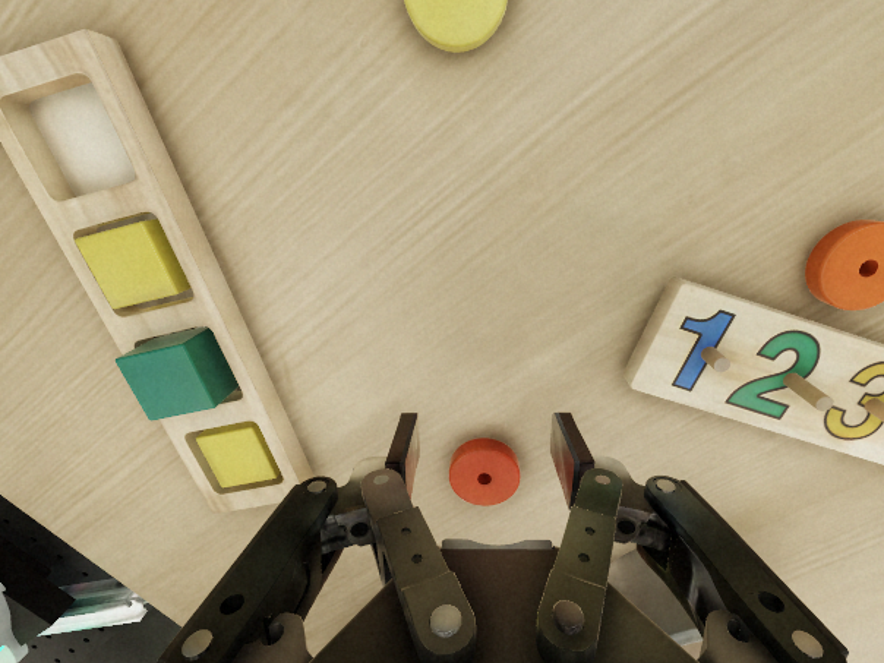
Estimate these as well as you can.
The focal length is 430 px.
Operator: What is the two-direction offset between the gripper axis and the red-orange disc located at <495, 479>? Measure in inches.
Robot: right by 0.3 in and down by 1.7 in
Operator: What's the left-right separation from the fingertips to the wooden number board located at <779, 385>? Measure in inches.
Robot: right by 5.2 in
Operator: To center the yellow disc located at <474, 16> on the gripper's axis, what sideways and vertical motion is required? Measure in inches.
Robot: left by 0.2 in and up by 6.1 in
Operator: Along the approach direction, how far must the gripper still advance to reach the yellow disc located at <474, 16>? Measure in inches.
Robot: around 0.5 in
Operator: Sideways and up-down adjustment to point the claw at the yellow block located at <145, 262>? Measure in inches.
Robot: left by 5.5 in and up by 2.7 in
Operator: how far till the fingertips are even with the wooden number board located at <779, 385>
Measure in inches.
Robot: around 0.4 in
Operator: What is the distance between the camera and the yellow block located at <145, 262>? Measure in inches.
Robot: around 6.9 in
